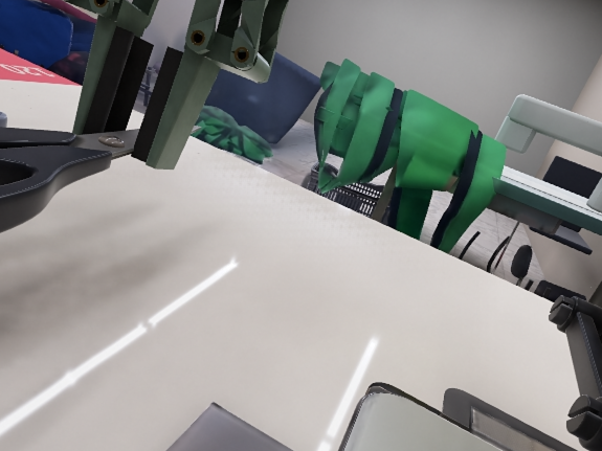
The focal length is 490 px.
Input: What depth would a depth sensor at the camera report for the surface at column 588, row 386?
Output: 0.11 m
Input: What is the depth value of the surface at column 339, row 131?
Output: 1.37 m
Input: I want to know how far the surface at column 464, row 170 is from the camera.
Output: 1.25 m
